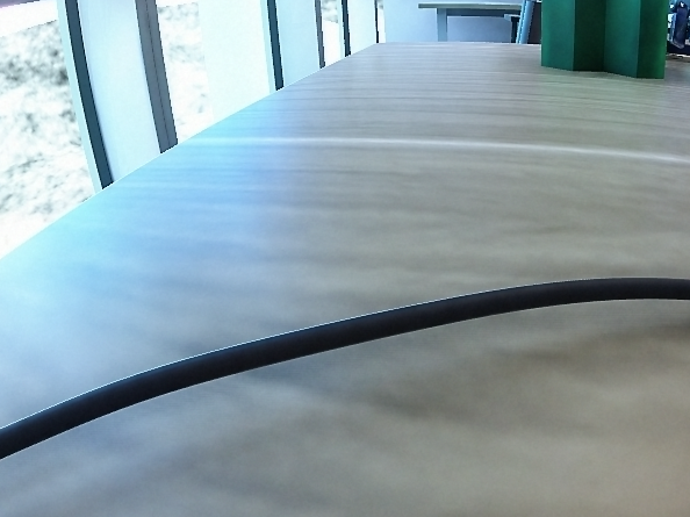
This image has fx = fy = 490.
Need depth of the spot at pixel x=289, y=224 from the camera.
roughly 0.133 m
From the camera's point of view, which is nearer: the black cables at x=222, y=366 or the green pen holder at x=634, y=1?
the black cables
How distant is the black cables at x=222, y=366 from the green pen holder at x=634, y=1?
roughly 0.373 m
